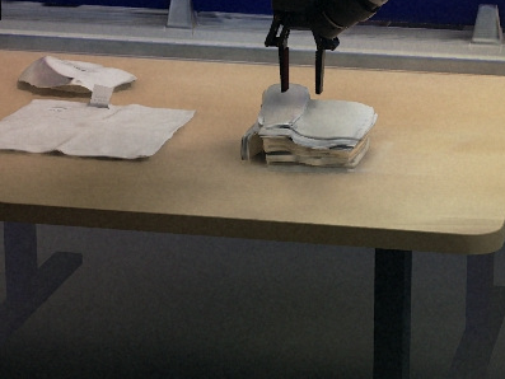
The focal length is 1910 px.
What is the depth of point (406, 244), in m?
2.69
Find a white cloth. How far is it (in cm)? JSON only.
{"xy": [279, 111], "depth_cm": 303.3}
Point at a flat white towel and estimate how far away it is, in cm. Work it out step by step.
Pixel: (126, 132)
Edges: (6, 116), (184, 125)
Apparent size = √((184 − 6)² + (125 − 116)²) = 178 px
Actual size ≈ 30.8 cm
Distance from the camera = focal length × actual size / apparent size = 1910 × 30.8 / 178 = 330.5 cm
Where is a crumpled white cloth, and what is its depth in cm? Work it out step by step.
Pixel: (45, 73)
Edges: (25, 69), (125, 82)
Apparent size = √((125 − 25)² + (82 − 69)²) = 101 px
Actual size ≈ 18.4 cm
Distance from the camera = focal length × actual size / apparent size = 1910 × 18.4 / 101 = 348.0 cm
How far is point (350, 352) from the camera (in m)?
4.18
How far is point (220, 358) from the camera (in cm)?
414.6
